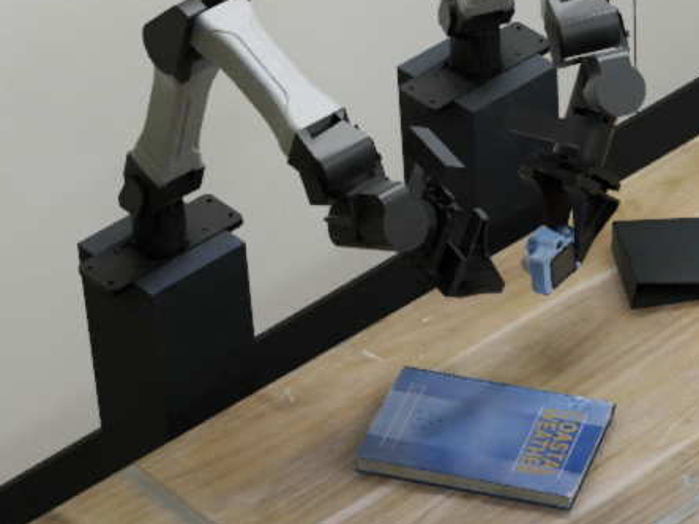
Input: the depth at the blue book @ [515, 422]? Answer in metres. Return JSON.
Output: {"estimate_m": 4.33}
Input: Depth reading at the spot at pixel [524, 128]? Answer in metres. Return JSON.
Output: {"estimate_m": 4.31}
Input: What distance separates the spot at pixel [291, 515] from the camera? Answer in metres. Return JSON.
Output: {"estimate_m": 4.26}
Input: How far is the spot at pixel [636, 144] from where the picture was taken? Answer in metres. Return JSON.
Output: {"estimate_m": 6.13}
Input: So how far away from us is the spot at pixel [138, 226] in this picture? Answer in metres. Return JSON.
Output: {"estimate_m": 4.62}
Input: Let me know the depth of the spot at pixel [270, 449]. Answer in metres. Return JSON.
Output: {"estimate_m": 4.35}
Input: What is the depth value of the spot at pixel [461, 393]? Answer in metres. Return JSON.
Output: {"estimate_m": 4.37}
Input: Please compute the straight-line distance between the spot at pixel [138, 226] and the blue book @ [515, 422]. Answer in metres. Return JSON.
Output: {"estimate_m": 0.56}
